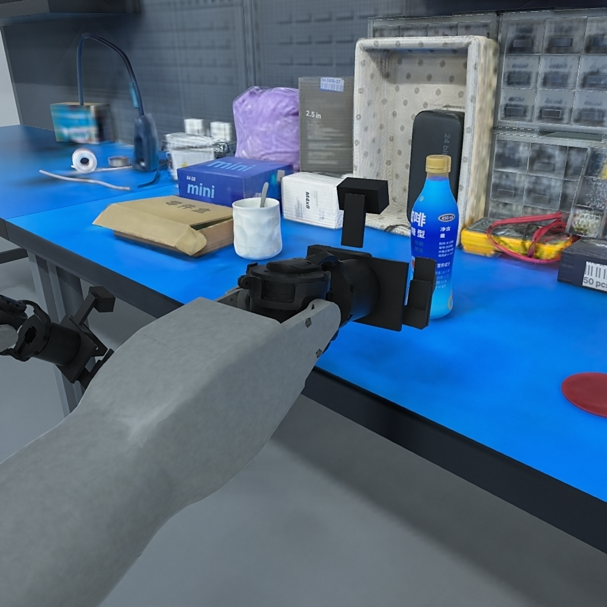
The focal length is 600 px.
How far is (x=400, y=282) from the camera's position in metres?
0.550

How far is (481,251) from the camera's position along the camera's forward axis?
1.017 metres

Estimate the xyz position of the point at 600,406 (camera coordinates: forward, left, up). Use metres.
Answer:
(0.598, -0.298, -0.103)

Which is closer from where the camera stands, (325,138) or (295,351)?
(295,351)

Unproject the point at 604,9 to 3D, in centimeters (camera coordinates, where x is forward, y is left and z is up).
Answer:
(85.8, -43.4, 42.3)

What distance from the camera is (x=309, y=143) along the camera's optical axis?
1246 mm

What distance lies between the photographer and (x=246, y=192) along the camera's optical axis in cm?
118.7

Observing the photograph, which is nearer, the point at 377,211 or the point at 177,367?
the point at 177,367

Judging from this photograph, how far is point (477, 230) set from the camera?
1013 mm

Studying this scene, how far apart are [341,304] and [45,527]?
285 millimetres

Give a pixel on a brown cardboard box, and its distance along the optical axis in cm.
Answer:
(167, 220), 105.1 cm

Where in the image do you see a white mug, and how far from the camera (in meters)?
[253, 238], 1.011 meters

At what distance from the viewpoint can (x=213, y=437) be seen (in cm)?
38.0

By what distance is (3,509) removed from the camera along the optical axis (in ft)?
1.028

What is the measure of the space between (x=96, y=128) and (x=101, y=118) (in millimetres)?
44

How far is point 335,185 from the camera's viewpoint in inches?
46.05

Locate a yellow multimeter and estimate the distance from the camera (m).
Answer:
(505, 236), 0.981 m

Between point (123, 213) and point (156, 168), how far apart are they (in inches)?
29.41

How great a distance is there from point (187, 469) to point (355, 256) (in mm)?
277

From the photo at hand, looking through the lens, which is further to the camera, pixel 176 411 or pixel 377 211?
pixel 377 211
